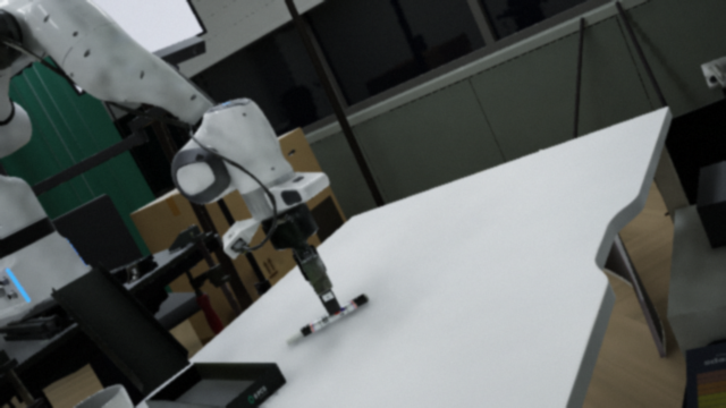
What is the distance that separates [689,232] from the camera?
1.29m

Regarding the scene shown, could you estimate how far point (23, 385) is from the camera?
3.661 ft

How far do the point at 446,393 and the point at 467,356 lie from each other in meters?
0.07

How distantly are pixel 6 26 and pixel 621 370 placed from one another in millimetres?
1708

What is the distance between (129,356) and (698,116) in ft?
4.46

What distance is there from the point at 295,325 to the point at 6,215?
600 mm

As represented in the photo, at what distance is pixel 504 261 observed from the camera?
101.6 centimetres

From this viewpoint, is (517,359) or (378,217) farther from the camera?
(378,217)

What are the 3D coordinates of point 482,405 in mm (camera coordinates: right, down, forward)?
(114, 192, 680)

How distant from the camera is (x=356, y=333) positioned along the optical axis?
1.02 m

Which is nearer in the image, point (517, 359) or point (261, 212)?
point (517, 359)

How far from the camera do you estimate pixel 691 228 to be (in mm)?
1304

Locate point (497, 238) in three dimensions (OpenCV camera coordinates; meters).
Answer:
(0.212, 0.055, 1.125)

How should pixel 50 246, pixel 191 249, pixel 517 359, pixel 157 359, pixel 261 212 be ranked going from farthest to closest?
pixel 191 249 > pixel 50 246 > pixel 157 359 > pixel 261 212 > pixel 517 359

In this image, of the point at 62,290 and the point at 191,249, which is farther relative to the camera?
the point at 191,249

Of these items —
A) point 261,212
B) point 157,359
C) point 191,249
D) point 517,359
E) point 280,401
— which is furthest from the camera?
point 191,249

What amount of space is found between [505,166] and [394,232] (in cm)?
30.2

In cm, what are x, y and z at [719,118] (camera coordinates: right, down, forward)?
(83.1, -19.9, 166.1)

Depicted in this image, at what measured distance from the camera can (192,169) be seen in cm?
105.2

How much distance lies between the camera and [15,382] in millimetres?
1115

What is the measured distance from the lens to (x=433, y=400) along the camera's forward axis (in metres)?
0.73

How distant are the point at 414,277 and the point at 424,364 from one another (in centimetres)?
32.3

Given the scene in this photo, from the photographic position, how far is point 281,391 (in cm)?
94.9
